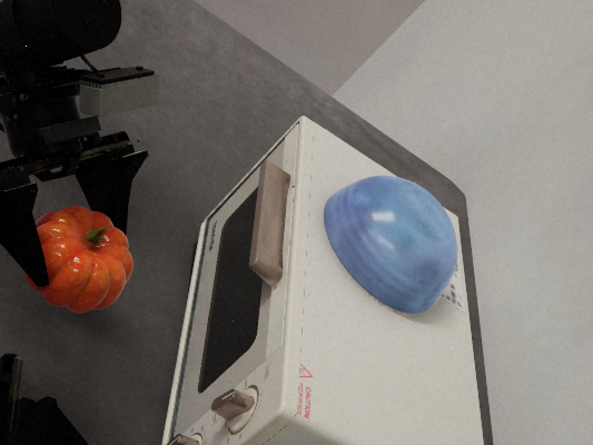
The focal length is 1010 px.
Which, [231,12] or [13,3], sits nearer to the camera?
[13,3]

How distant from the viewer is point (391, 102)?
1.979 m

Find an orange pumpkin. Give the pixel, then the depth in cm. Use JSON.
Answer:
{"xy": [77, 280], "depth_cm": 74.4}

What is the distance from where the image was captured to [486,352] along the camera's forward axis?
130.5 centimetres

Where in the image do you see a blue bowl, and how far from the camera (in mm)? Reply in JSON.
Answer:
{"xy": [373, 245], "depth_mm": 836}

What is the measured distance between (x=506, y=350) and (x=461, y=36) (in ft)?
2.576

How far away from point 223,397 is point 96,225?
0.543ft

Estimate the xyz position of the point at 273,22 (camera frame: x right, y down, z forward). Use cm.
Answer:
(-5.0, -42.8, 216.2)

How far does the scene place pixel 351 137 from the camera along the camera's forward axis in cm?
143.4

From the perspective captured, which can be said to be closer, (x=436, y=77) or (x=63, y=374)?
(x=63, y=374)

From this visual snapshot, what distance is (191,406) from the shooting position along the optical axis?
842mm

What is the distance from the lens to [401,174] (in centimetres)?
146.3

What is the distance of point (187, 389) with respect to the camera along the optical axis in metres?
0.869

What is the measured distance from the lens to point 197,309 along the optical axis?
94.7 cm

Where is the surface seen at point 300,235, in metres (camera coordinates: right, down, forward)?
(0.004, 0.011, 0.837)

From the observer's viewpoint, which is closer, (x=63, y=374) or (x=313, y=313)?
(x=313, y=313)

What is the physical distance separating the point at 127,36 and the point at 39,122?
514 millimetres

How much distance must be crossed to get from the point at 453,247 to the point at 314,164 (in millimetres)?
149

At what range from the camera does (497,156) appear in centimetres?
153.6
